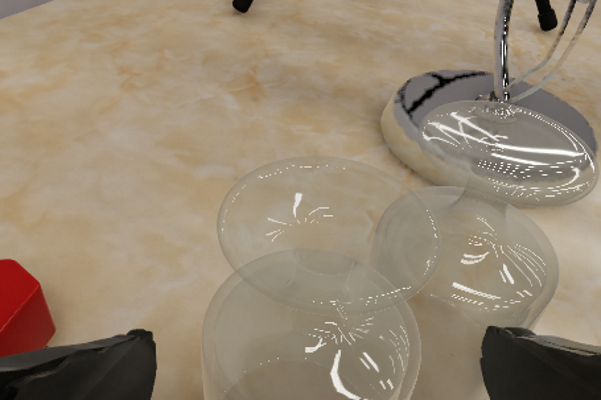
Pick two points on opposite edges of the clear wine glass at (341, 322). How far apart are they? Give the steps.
Physical span ≈ 6.5 cm
Edges: (208, 304), (420, 334)
Span in pixels = √((420 - 208)² + (334 - 304)²) = 214 px
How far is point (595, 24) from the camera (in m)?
0.60
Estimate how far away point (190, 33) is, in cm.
48.0
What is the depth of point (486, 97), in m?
0.36
